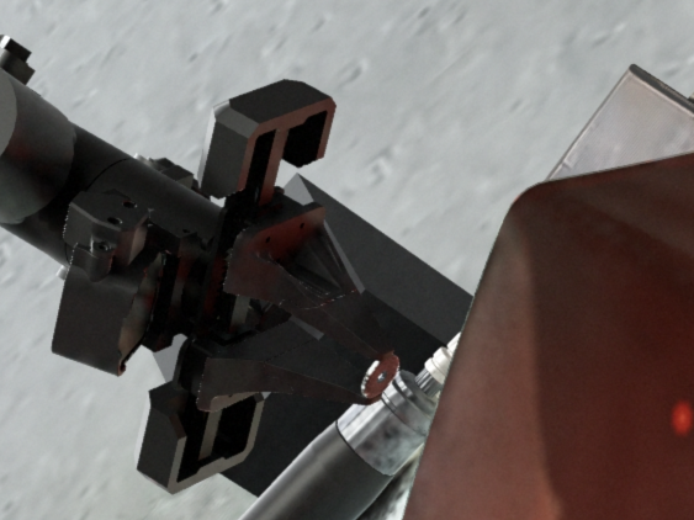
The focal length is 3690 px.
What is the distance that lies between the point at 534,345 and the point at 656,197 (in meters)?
0.088

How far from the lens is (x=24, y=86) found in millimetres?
1579

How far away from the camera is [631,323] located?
166.7cm

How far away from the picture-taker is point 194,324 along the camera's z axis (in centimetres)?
160.5

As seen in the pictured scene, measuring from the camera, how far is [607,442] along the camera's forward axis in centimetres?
165.6

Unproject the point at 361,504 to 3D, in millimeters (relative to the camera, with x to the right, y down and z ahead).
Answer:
(8, 131, 1969)

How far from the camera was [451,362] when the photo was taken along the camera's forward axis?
5.253ft

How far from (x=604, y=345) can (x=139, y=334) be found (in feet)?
0.703

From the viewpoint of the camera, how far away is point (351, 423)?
6.431 ft

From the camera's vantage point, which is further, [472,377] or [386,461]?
[386,461]

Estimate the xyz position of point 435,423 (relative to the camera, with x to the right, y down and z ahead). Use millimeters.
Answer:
(38, 70, 1591)

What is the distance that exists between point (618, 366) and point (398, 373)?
1.034ft

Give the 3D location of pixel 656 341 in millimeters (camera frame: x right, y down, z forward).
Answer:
(141, 37, 1679)

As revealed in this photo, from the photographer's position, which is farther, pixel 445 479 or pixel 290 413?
pixel 290 413

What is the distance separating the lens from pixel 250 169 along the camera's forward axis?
157.9cm

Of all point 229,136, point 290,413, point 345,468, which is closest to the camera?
point 229,136

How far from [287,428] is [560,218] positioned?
0.522m

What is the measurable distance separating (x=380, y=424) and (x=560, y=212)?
0.344 meters

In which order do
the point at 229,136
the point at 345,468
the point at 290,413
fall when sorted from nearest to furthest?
the point at 229,136 < the point at 345,468 < the point at 290,413

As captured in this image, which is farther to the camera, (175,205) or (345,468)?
(345,468)

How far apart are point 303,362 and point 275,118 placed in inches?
4.43

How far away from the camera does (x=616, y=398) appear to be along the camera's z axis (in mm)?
1661

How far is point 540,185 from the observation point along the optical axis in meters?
1.622
